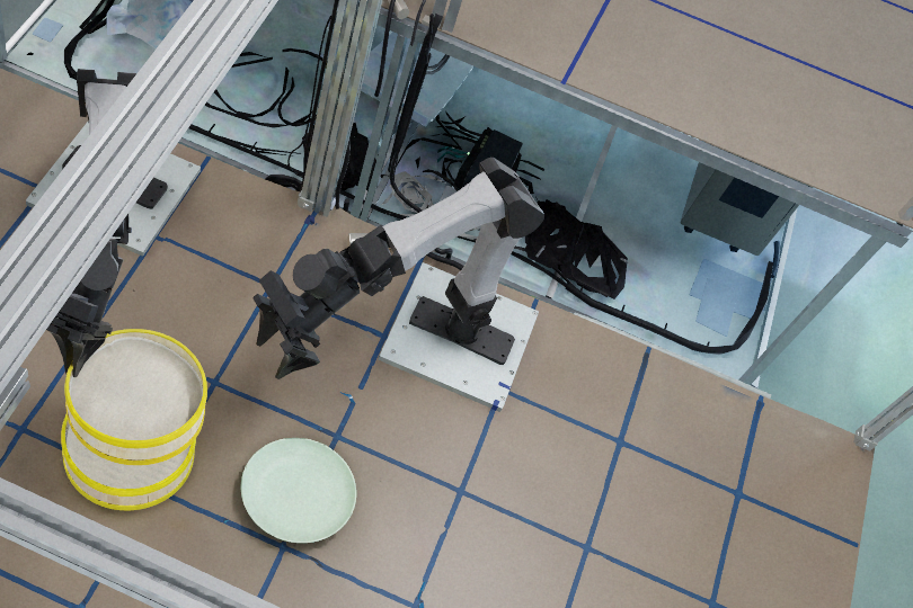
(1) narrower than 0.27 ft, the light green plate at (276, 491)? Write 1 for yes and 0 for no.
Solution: 0
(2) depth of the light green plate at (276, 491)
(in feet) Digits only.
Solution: 6.0
